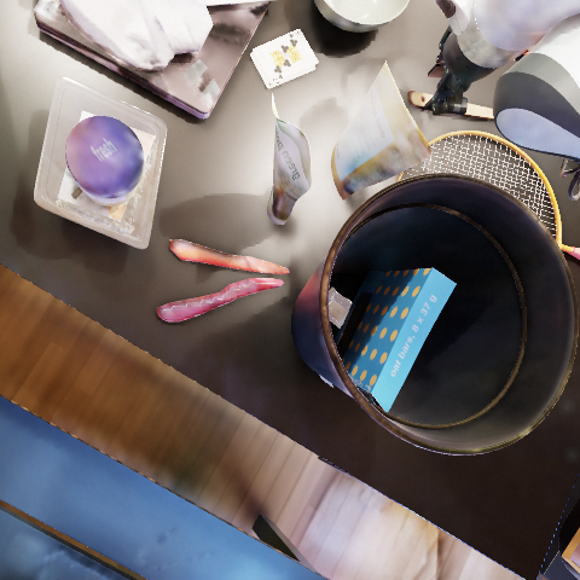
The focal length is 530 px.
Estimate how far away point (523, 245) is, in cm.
57.9
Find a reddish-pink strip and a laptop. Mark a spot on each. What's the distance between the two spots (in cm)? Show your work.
Reddish-pink strip: at (213, 302), depth: about 75.3 cm
Laptop: at (225, 40), depth: about 78.9 cm
Offset in the image plane: about 39.2 cm
Depth offset = 78.9 - 75.3 = 3.6 cm
Total distance = sqrt(offset in the image plane^2 + depth offset^2) = sqrt(39.2^2 + 3.6^2) = 39.4 cm
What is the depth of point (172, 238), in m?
0.761
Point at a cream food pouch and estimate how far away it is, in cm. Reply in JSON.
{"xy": [388, 128], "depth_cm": 67.2}
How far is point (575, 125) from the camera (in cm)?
50.0
